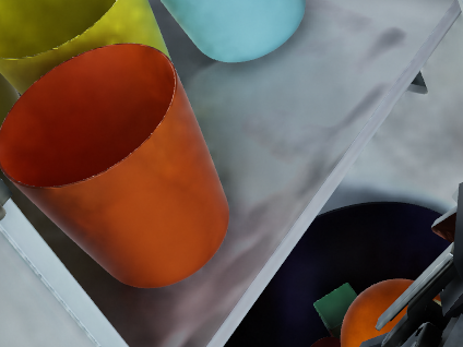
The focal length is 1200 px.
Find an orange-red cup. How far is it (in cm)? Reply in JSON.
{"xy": [111, 168], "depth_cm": 44.2}
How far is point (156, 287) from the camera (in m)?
0.506
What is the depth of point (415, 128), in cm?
67.9
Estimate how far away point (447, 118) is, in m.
0.654
